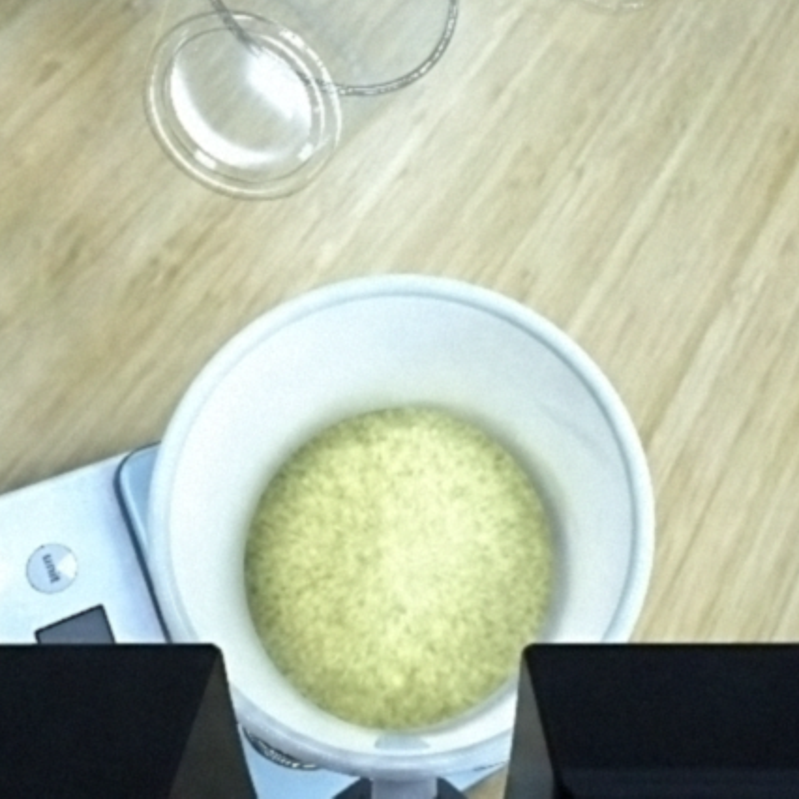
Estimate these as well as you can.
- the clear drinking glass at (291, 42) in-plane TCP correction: 2 inches left, then 3 inches up.
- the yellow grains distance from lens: 7 inches.
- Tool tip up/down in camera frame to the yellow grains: Up.
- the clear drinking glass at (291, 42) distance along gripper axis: 12 inches.
